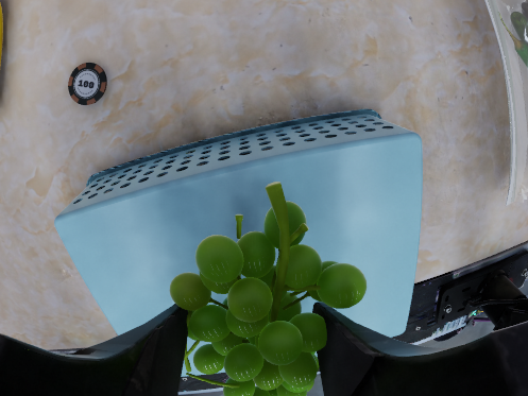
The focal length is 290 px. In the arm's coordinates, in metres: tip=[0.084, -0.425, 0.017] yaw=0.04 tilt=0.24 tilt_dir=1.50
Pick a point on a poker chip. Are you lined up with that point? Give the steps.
Poker chip: at (95, 85)
Where the gripper would land: (245, 241)
Offset right in the picture ≈ -0.126 m
Offset up in the picture ≈ 0.119 m
Picture right, in the arm's axes = (cos(yaw), sin(yaw)) = (cos(0.04), sin(0.04)) = (0.999, 0.040)
Picture up, in the arm's axes = (-sin(yaw), cos(yaw)) = (-0.040, 0.999)
Move = offset right · picture right + offset up · picture up = -0.126 · (0.999, 0.040) + 0.119 · (-0.040, 0.999) = (-0.131, 0.114) m
Goal = tip + move = (0.084, -0.425) + (-0.131, 0.114) = (-0.047, -0.311) m
Length of the move = √((-0.131)² + 0.114²) = 0.174 m
Lined up (within 0.02 m)? 0.174 ≥ 0.02, so no
